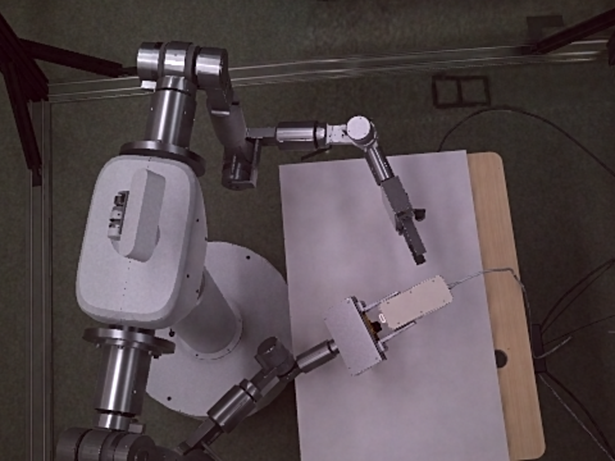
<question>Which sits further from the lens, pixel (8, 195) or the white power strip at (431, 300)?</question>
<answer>pixel (8, 195)</answer>
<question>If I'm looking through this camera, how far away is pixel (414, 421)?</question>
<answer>2.29 m</answer>
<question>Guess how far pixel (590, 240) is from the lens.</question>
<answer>3.05 m</answer>
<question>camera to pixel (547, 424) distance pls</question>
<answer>2.90 m</answer>
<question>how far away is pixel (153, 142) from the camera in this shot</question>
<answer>1.83 m</answer>
